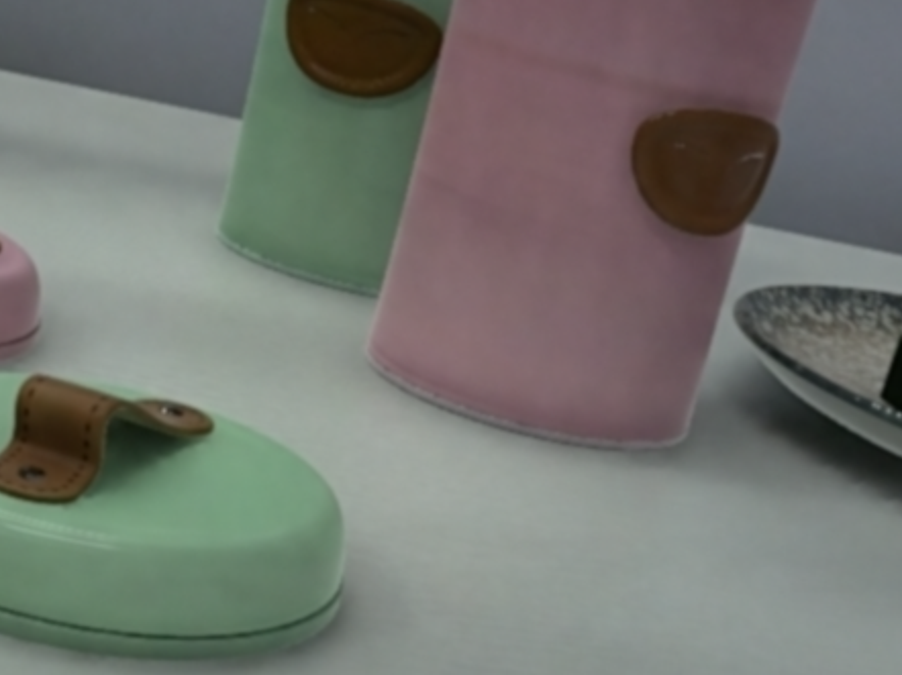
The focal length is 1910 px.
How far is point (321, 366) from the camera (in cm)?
59.2
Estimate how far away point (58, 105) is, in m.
0.93
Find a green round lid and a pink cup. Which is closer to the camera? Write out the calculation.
Green round lid: at (127, 563), depth ~ 36.1 cm
Pink cup: at (656, 129), depth ~ 53.4 cm
Comparison: 36.1 < 53.4
Closer to the camera: green round lid
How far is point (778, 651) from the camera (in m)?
0.45
